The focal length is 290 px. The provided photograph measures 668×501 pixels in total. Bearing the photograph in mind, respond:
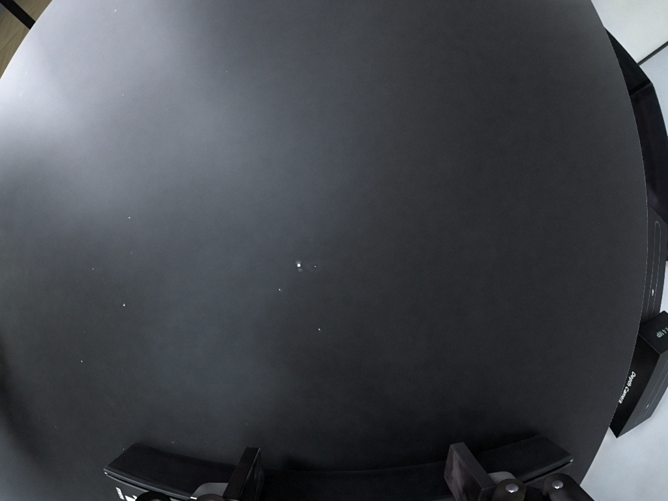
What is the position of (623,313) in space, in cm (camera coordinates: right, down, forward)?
(20.2, 4.4, 12.7)

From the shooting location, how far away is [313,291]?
124mm

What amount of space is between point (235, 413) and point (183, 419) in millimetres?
31

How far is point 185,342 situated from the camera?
0.121 metres

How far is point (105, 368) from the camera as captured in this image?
0.118m

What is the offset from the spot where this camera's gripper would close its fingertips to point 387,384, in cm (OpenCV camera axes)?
(1.4, -3.8, 0.3)

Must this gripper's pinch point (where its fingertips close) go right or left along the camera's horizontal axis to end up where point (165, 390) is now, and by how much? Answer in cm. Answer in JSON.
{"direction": "left", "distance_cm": 9.6}

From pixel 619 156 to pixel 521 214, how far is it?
0.131 meters

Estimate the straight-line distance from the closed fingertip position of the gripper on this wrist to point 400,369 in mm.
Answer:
50

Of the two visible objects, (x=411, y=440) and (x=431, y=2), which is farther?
(x=431, y=2)

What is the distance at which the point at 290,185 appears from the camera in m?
0.127

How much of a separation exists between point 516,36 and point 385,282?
0.204m

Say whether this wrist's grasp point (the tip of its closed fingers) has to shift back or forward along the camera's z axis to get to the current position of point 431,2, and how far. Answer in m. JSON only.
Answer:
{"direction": "forward", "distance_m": 0.021}

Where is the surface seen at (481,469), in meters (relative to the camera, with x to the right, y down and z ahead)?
(0.059, 0.087, 0.081)

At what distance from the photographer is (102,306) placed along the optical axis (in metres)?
0.121

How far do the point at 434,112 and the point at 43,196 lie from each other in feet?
0.831

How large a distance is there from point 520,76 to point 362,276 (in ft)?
0.541

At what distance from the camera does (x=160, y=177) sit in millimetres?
127

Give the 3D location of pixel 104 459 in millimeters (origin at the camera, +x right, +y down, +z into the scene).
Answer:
(-152, 138, 112)

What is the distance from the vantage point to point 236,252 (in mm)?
125

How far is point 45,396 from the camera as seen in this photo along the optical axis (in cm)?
11.3

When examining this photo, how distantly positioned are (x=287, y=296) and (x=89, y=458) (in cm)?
19.4

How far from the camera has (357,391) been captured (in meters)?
0.121
